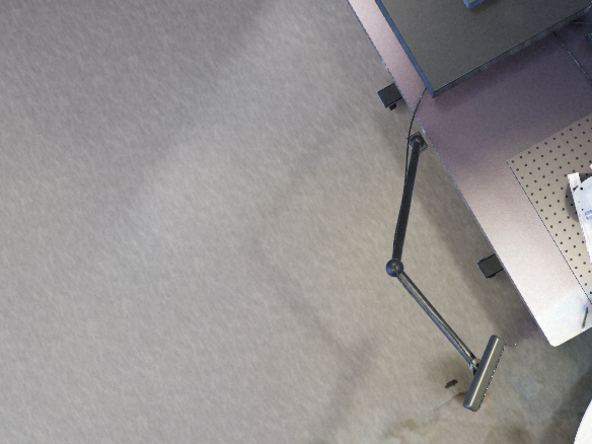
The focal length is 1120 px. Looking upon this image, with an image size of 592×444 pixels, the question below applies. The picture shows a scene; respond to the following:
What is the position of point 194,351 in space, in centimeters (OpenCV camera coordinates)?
(-35.2, 44.7, 385.6)

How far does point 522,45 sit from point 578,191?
41.8 cm

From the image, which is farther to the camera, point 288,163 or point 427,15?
point 288,163

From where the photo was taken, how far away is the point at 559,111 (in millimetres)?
3020

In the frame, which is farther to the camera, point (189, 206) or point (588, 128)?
point (189, 206)

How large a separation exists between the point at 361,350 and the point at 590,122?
3.969 ft

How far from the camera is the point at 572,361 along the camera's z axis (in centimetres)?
372.5

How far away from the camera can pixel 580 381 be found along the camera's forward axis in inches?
146.25

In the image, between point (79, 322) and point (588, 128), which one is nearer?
point (588, 128)

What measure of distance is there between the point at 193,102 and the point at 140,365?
940 mm

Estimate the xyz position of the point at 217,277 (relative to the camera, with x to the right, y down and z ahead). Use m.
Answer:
(-0.273, 0.192, 3.877)

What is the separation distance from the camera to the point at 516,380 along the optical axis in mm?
3736

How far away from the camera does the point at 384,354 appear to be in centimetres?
378.9

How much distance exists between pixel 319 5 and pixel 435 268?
3.325 ft

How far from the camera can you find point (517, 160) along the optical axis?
3.003m

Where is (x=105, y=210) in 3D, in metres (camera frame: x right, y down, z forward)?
(-0.672, -0.041, 3.944)

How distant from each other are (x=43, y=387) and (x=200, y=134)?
3.422 feet

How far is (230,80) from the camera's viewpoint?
3953mm

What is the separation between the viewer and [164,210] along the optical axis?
12.871 feet

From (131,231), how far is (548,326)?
1.598 metres

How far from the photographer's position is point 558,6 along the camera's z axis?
2.958m
